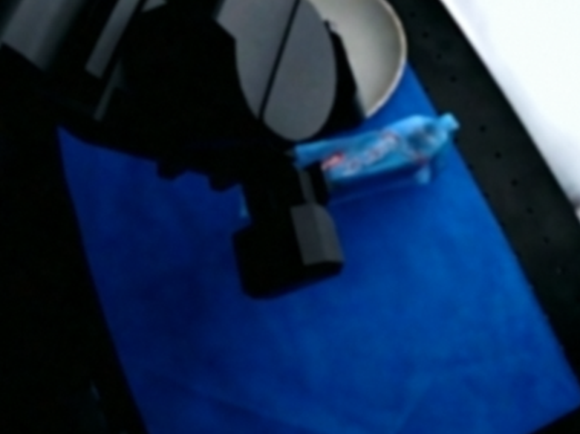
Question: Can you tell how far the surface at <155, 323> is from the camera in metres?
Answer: 0.442 m.

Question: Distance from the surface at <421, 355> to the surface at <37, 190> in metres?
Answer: 0.413 m.

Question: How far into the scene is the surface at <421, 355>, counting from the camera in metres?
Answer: 0.397 m.

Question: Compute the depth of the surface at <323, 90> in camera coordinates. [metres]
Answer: 0.195 m.

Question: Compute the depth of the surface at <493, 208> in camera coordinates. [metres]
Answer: 0.424 m.

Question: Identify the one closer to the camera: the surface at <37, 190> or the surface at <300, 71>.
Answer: The surface at <300, 71>.

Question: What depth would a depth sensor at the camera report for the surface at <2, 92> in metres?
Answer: 0.174 m.

